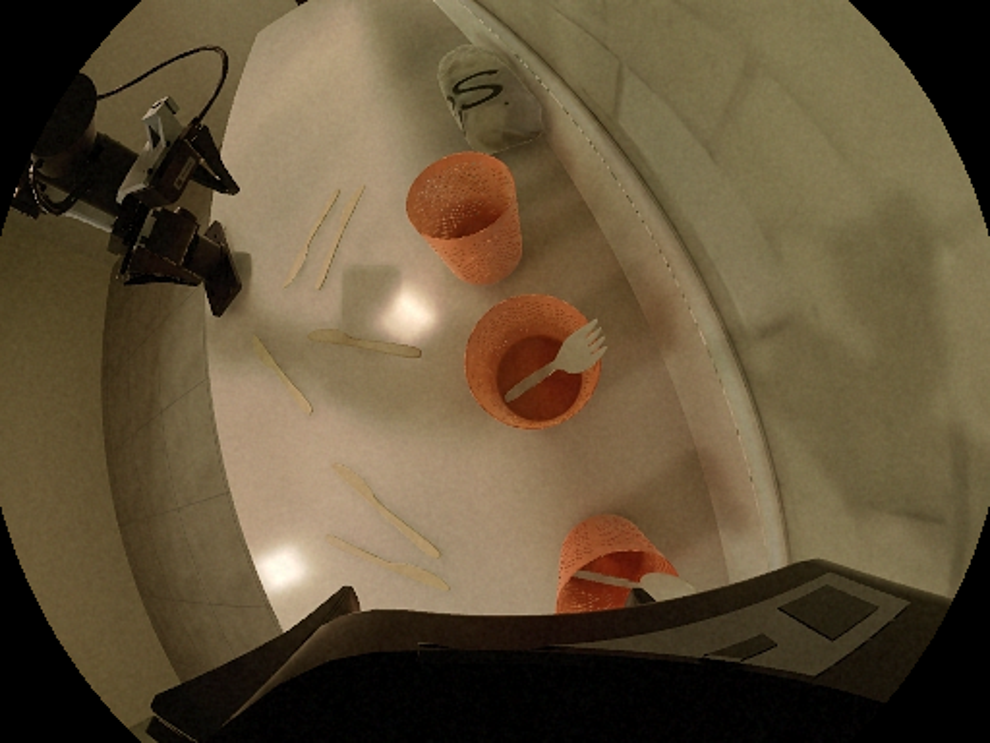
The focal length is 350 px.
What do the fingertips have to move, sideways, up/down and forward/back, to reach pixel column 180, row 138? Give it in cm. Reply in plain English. To get to pixel column 180, row 138: 21.7 centimeters left, 22.2 centimeters up and 10.8 centimeters forward.
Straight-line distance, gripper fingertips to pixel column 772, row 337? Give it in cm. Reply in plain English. 20.8 centimeters from the fingertips.
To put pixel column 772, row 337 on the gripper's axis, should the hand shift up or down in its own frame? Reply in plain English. For pointing at pixel column 772, row 337, the required vertical shift in the gripper's own frame is up.
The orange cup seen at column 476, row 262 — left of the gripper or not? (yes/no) Yes
